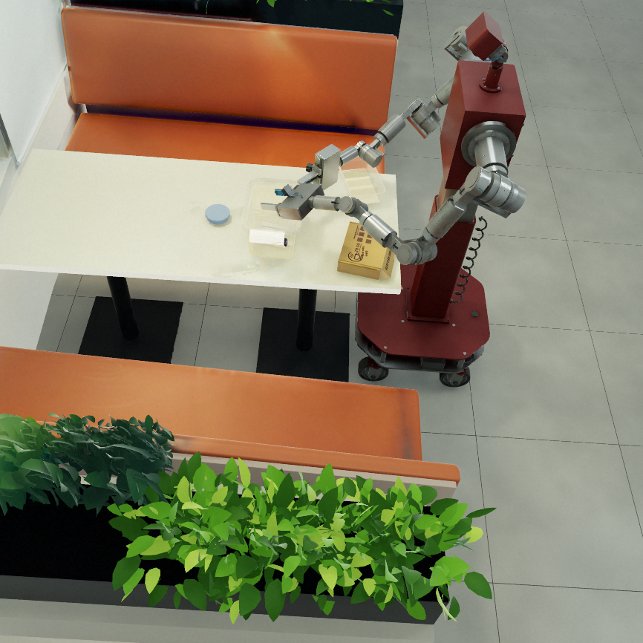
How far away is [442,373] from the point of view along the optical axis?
289.6 centimetres

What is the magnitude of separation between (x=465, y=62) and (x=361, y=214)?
0.563 meters

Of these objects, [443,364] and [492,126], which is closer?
[492,126]

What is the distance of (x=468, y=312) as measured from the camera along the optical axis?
9.276 ft

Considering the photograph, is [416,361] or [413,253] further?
[416,361]

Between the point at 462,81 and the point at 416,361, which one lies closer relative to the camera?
the point at 462,81

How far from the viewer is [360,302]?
9.271 feet

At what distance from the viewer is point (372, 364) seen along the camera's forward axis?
2.837 metres

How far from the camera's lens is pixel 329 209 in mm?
2140

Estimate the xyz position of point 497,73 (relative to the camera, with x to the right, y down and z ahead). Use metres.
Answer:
(0.506, -0.713, 1.984)

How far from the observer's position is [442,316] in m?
2.776

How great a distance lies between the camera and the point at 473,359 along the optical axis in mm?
2797

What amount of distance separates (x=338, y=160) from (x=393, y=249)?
0.549 meters

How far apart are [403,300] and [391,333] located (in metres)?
0.183

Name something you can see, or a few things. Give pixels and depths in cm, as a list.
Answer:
- clear plastic storage box [272, 249]: 232.8 cm

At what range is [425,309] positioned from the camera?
274.8 cm

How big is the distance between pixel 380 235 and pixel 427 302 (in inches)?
28.75

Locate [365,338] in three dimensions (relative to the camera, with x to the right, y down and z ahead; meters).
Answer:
(0.182, 0.069, 2.831)
